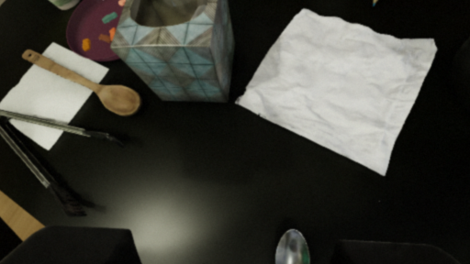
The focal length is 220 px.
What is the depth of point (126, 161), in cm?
33.0
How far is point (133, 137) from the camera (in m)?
0.343
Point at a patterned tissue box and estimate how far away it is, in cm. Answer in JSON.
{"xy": [172, 37], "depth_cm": 22.5}
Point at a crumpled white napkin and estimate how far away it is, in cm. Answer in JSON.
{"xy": [363, 79], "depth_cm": 30.9}
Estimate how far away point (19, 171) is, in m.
0.356
